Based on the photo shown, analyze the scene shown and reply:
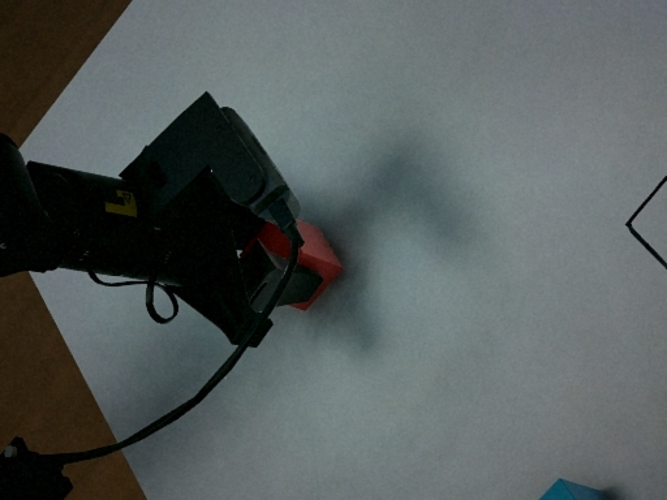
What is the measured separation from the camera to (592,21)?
39.19 inches

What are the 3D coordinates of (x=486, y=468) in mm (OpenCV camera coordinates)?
(88, 125, 961)

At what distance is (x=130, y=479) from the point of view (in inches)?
88.85

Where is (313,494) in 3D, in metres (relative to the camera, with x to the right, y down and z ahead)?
(-0.013, 0.152, 1.041)

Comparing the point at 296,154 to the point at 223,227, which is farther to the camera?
the point at 296,154

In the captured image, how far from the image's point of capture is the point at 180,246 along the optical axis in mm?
983

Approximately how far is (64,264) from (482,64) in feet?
0.951

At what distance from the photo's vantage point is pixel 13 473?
1.177 meters

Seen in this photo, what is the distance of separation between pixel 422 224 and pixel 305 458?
0.540 feet

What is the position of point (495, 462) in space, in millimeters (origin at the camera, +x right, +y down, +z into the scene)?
(93, 122, 958)

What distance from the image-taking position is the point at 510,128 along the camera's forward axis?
3.330 ft

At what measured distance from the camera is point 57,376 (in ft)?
7.915

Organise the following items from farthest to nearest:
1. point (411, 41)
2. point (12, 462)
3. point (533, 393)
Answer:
point (411, 41)
point (533, 393)
point (12, 462)

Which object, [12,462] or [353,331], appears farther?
[353,331]

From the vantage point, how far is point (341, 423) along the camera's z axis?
1.041m

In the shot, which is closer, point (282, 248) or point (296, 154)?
point (282, 248)

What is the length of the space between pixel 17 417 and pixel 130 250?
5.072 feet

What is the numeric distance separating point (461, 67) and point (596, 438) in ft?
0.865

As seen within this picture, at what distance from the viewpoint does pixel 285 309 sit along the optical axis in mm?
1098

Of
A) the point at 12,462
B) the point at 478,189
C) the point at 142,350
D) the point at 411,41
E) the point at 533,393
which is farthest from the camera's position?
the point at 142,350

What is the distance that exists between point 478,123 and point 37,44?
1.738 m

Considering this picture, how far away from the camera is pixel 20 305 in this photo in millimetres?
2513

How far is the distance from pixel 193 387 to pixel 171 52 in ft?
0.865
